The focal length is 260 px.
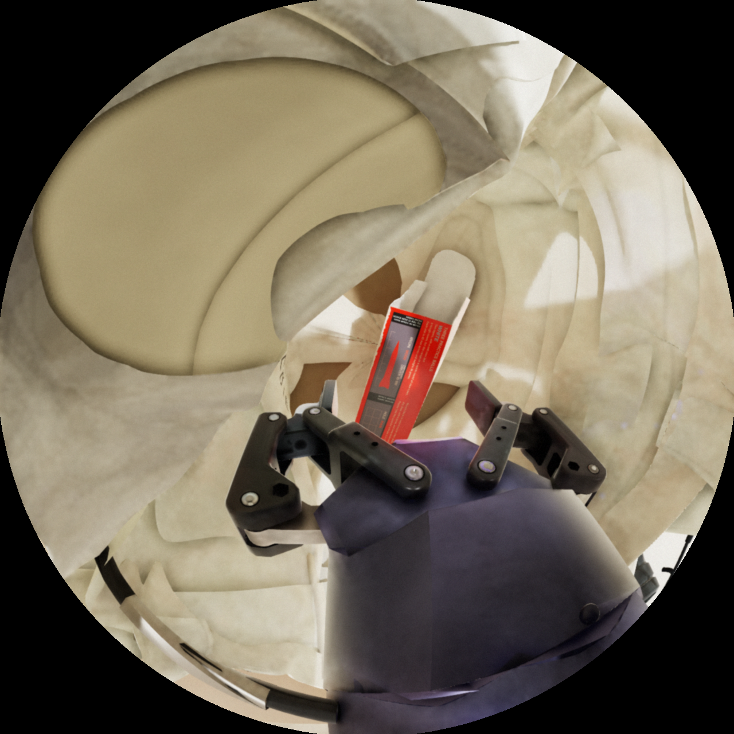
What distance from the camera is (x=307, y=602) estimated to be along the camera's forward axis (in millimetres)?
116

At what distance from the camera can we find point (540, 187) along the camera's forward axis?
4.47 inches

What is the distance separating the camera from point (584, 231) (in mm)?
92

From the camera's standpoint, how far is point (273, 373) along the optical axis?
16.0cm

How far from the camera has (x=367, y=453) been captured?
0.263 ft

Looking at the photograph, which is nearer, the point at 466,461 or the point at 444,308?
the point at 466,461

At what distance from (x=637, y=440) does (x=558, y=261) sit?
0.384ft

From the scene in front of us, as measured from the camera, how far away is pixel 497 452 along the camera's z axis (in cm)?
7.9

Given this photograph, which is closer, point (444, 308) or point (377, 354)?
point (377, 354)

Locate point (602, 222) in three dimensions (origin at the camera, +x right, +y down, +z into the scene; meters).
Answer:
(0.103, -0.063, 0.064)

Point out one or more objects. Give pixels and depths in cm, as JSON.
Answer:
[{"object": "red box", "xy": [393, 373], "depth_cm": 18.0}]

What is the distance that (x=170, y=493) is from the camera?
71mm

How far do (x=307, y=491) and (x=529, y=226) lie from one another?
269mm

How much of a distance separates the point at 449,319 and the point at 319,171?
8.03 inches

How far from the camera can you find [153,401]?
1.3 centimetres

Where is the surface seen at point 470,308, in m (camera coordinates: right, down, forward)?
(0.093, -0.053, 0.212)
